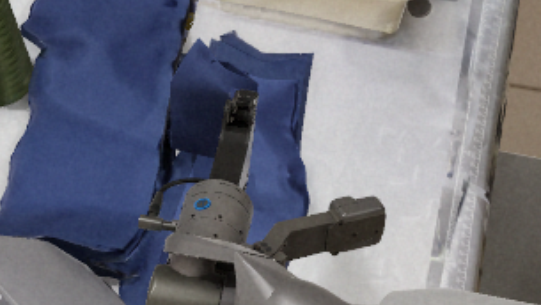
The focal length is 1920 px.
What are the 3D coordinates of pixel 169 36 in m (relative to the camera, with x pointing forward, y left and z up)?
(1.933, 0.102, 0.117)

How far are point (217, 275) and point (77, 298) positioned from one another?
28.4 centimetres

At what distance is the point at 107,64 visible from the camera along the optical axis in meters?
1.904

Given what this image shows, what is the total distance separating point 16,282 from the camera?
5.375 ft

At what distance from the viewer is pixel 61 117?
74.41 inches

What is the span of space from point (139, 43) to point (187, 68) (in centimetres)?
23.3

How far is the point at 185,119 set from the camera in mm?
1760

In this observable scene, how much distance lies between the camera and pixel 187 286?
145.3 cm

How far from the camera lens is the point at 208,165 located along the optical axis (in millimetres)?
1884

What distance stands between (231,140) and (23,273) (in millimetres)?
229

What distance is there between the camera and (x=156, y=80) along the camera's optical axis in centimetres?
190.1

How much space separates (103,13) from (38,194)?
0.701 ft

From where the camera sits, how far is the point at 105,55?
6.262ft

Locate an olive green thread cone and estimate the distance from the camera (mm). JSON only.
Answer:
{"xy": [6, 52], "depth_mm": 1841}

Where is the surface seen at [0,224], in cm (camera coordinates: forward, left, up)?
(181.4, 25.6, -6.8)
